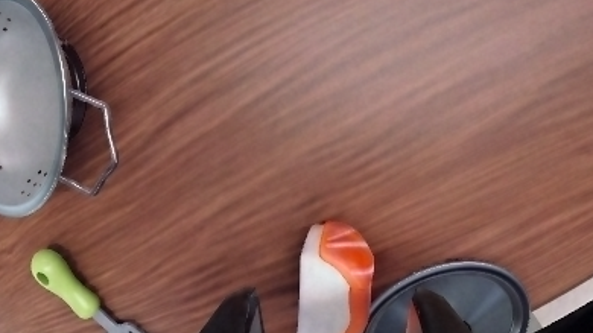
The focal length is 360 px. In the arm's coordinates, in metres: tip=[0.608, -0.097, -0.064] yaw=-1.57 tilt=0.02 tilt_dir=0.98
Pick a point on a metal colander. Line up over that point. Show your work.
Metal colander: at (20, 120)
Going straight down, the gripper lands at: (335, 294)
Error right in the picture ≈ -0.153 m
Error up in the picture ≈ 0.072 m
Picture right, in the arm's axes = (cos(yaw), sin(yaw)) = (cos(-1.57), sin(-1.57)) = (0.001, -1.000)
Picture up, in the arm's axes = (-sin(yaw), cos(yaw)) = (1.000, 0.001)
Move = error right × picture right + error up × picture up = -0.153 × (0.001, -1.000) + 0.072 × (1.000, 0.001) = (0.072, 0.153) m
New position = tip + move = (0.608, -0.097) + (0.072, 0.153) = (0.680, 0.056) m
Distance to move = √(0.072² + 0.153²) = 0.169 m
Already lined up (within 0.02 m)? 0.169 ≥ 0.02, so no
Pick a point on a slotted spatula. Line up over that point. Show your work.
Slotted spatula: at (63, 282)
Going straight down, the gripper lands at: (335, 294)
Error right in the picture ≈ -0.145 m
Error up in the picture ≈ -0.014 m (measured parallel to the ground, though from here the point appears above the landing spot)
Picture right, in the arm's axes = (cos(yaw), sin(yaw)) = (cos(-1.57), sin(-1.57)) = (0.001, -1.000)
Picture up, in the arm's axes = (-sin(yaw), cos(yaw)) = (1.000, 0.001)
Move = error right × picture right + error up × picture up = -0.145 × (0.001, -1.000) + (-0.014) × (1.000, 0.001) = (-0.014, 0.145) m
New position = tip + move = (0.608, -0.097) + (-0.014, 0.145) = (0.594, 0.048) m
Distance to move = √((-0.014)² + 0.145²) = 0.146 m
Already lined up (within 0.02 m)? 0.146 ≥ 0.02, so no
